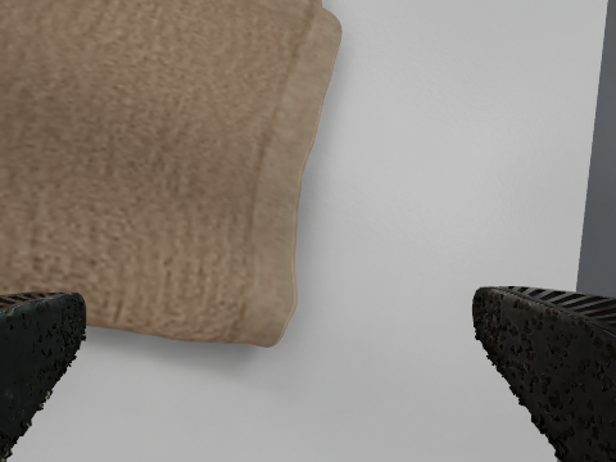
[request] From this vantage point, how far off is the spot at pixel (520, 303) in cm? Digits only.
[reply] 11.9
[request] I'd like the distance from the camera to the spot at pixel (280, 238). (in cm) Digits only.
[reply] 21.5
[request] The spot at pixel (8, 343) is how far from the camera in cm? Digits only.
[reply] 10.3
